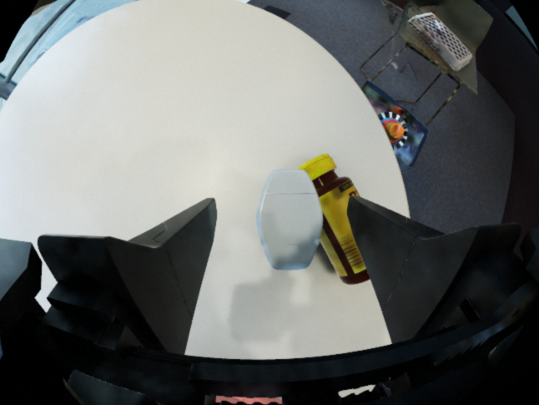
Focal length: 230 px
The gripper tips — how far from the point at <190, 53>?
About 25.5 centimetres
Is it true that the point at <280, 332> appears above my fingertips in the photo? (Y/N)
N
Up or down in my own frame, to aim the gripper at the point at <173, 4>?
Up
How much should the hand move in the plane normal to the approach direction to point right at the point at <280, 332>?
Right 0.7 centimetres, down 15.6 centimetres
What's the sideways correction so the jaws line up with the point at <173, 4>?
Left 15.3 centimetres
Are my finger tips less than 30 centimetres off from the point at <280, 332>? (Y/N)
Y
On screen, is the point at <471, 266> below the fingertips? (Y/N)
Y
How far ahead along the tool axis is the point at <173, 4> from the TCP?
About 27.7 centimetres
